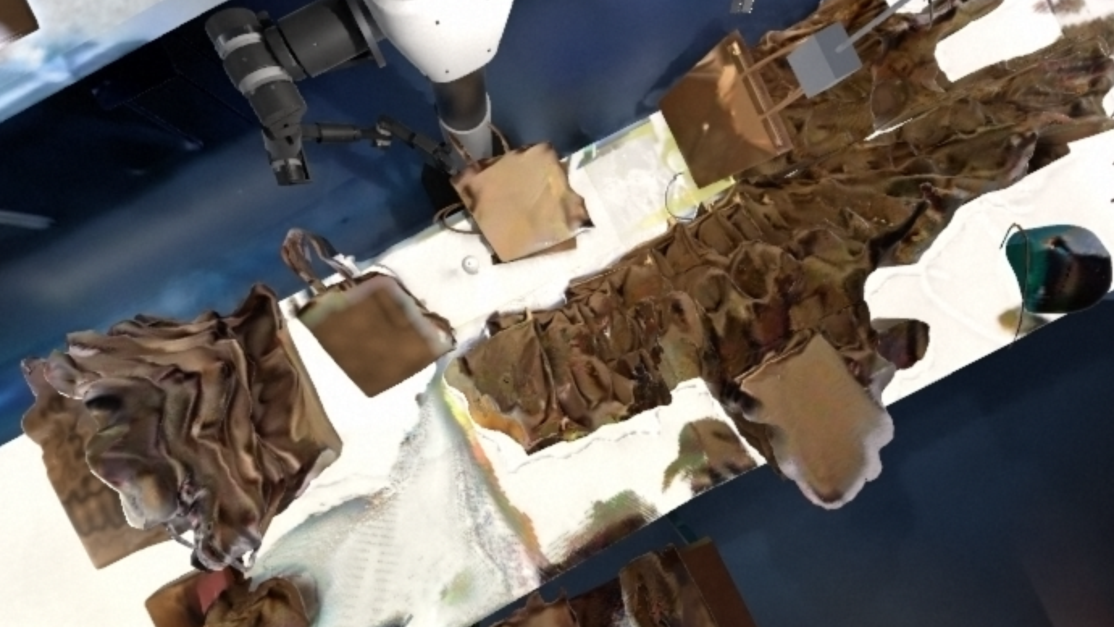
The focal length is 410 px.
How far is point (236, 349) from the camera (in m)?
1.115
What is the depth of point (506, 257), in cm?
133.6
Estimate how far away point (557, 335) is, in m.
1.225
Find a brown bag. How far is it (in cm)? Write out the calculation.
Location: (728, 120)
Edges: (720, 42), (774, 156)
Apparent size = √((774 - 720)² + (156 - 42)²) = 126 px
Real size ≈ 36.6 cm
Depth = focal length × real size / apparent size = 410 × 36.6 / 126 = 119.1 cm
